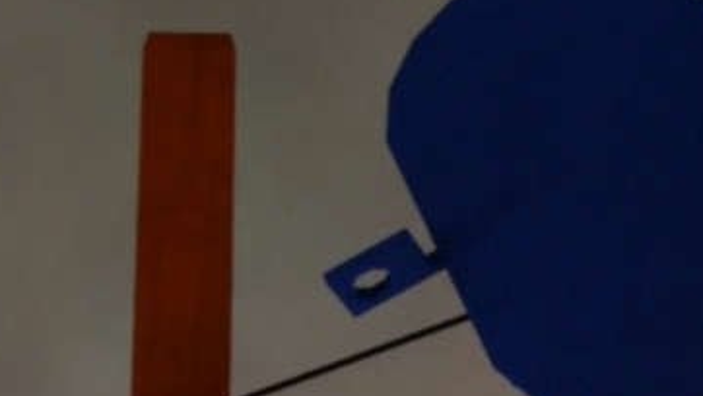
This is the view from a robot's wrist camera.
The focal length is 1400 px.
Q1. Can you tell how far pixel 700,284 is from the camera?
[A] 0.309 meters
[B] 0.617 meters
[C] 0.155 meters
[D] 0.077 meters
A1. [A] 0.309 meters

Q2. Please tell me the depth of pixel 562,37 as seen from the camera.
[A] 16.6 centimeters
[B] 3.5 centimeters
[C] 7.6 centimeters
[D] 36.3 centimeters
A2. [D] 36.3 centimeters

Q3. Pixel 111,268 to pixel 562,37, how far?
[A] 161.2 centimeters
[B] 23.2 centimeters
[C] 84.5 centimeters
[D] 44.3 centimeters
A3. [D] 44.3 centimeters

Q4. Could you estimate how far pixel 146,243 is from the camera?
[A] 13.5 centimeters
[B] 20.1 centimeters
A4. [B] 20.1 centimeters

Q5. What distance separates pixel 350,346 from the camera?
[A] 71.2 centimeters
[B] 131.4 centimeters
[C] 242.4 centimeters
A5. [A] 71.2 centimeters

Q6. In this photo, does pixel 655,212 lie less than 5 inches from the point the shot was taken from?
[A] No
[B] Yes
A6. [A] No

